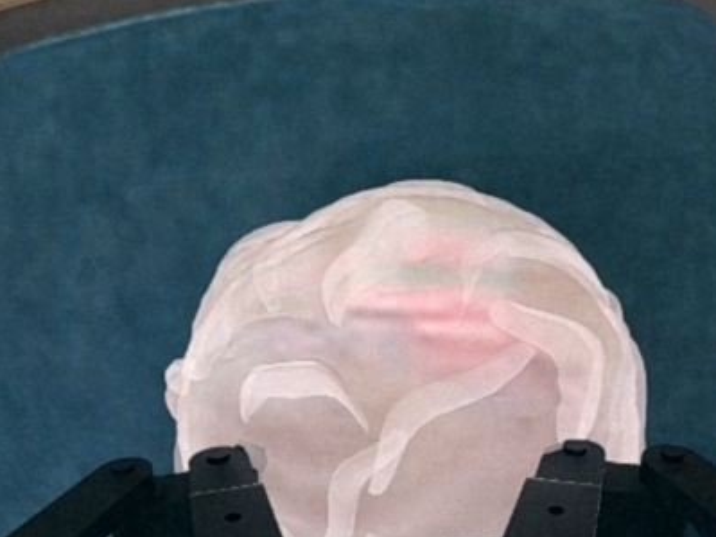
the surface at <271, 81> camera distance	11.7 inches
the surface at <162, 331> depth (from camera)	12.7 inches
the surface at <707, 306> camera distance	11.8 inches
straight-line distance the surface at <124, 194> to the surface at <707, 306>	13.3 inches
the surface at <180, 309> range from camera	12.6 inches
estimated depth of the surface at <485, 8>	11.1 inches
